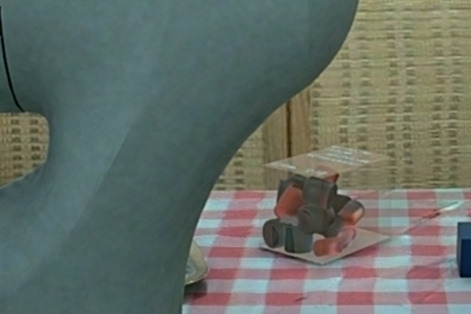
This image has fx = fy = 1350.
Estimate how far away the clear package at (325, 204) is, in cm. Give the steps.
True span ~ 12.4 cm
Edges: (259, 204), (391, 204)
Span in pixels = 391 - 259 = 132 px
Distance from the camera = focal length * true span / span in pixels = 1350 * 12.4 / 132 = 126.8 cm
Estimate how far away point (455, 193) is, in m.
1.423
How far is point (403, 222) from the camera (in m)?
1.321
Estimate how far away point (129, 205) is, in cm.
48.9
